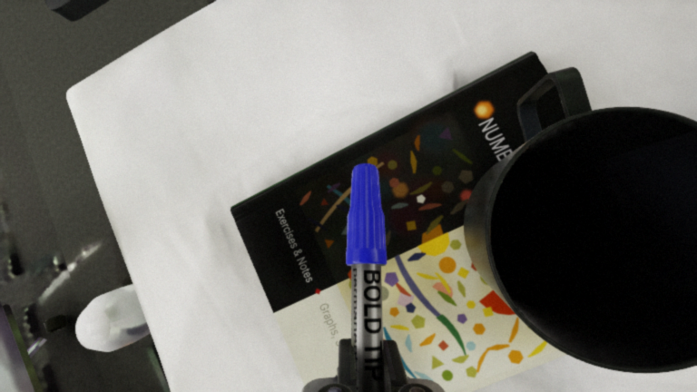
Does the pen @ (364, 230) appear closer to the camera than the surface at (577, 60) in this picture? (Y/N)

Y.

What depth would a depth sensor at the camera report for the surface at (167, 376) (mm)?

294 mm.

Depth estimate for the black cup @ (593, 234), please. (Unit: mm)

214 mm.

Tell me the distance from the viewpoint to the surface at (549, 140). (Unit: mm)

184 mm.

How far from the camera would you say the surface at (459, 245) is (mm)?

230 mm.

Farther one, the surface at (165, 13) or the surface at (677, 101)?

The surface at (165, 13).

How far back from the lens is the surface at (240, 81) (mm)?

298 mm.

